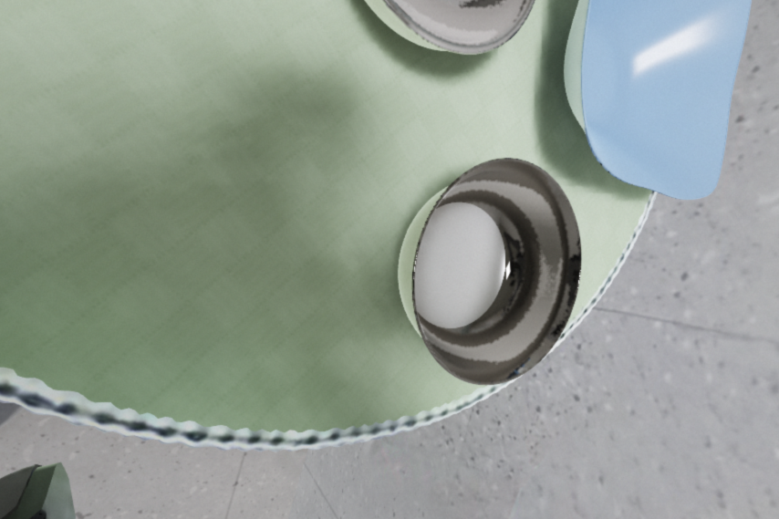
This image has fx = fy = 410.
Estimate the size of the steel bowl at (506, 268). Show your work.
Actual size ≈ 12.3 cm
Opposite edges: (417, 332), (573, 212)
Size in pixels = √((573 − 417)² + (332 − 212)²) = 197 px
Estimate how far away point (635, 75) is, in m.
0.346
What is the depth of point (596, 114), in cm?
33.5
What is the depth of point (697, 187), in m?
0.325
